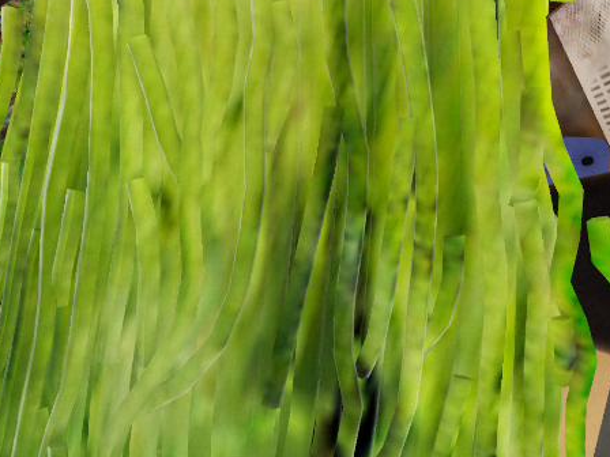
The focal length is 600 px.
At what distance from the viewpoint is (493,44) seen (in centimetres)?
7.9

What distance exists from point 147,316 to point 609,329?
1.758 feet

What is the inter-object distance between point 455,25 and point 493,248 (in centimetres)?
3.0

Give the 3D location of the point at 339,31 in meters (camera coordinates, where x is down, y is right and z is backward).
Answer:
(-0.023, 0.004, -0.075)

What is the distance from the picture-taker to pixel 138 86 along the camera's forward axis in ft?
0.241

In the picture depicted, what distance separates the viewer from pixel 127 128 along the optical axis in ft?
0.238

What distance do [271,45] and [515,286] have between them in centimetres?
4.7

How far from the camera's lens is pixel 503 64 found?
8.7 centimetres

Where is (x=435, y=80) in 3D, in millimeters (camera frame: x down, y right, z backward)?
(-19, 17, -83)

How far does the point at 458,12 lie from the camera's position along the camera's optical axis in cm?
8.4

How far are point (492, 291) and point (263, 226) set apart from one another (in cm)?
3.1

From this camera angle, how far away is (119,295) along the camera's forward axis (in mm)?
69

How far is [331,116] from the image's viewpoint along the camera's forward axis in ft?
0.249

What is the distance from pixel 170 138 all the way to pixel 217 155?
1.0 centimetres

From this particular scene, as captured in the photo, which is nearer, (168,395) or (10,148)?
(168,395)

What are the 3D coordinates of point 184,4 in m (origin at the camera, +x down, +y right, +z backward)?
(-0.026, -0.014, -0.072)

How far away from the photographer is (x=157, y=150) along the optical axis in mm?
78

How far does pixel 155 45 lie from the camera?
78 millimetres
